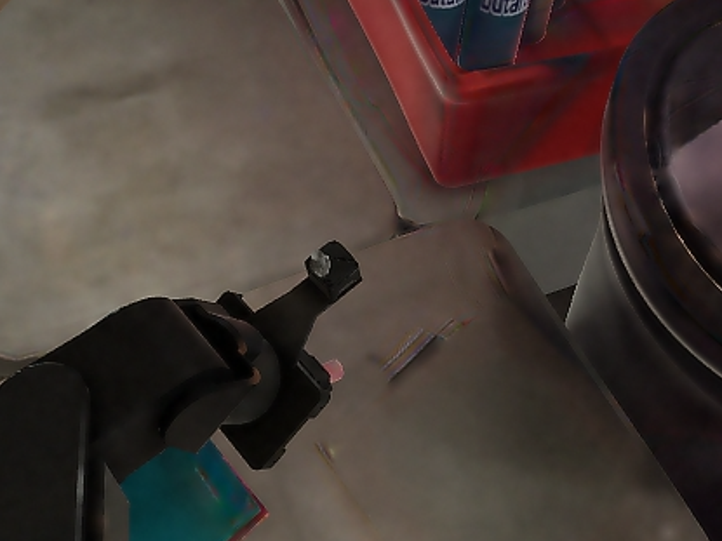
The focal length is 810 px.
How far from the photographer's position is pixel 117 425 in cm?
41.6

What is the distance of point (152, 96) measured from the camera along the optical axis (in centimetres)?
89.4

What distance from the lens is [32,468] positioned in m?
0.391

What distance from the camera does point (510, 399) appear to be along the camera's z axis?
27.59 inches

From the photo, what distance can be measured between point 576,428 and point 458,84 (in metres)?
0.311

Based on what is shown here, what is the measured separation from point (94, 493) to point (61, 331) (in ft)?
1.207

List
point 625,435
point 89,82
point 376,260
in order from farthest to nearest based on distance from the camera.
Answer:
point 89,82 → point 376,260 → point 625,435

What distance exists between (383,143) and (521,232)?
0.203 metres

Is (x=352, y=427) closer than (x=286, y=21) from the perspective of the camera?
Yes

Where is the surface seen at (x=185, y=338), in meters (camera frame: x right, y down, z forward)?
(-0.092, 0.035, 0.448)

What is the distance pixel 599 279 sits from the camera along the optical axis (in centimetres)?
72.9

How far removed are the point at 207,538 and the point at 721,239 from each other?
1.370 feet

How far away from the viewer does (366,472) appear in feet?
2.176

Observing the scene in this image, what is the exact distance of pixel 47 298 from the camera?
742 mm

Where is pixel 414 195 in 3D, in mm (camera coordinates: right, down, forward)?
(56, -78, 834)

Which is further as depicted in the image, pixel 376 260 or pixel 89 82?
pixel 89 82

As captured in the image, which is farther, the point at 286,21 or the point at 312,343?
the point at 286,21

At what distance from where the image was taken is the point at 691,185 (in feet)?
1.939

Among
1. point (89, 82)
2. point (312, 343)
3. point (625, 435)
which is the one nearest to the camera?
point (625, 435)

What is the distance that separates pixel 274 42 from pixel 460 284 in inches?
15.08

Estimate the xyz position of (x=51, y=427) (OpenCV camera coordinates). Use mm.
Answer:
(-143, 72, 402)

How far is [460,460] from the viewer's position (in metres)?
0.670

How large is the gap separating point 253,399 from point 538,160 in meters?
0.457
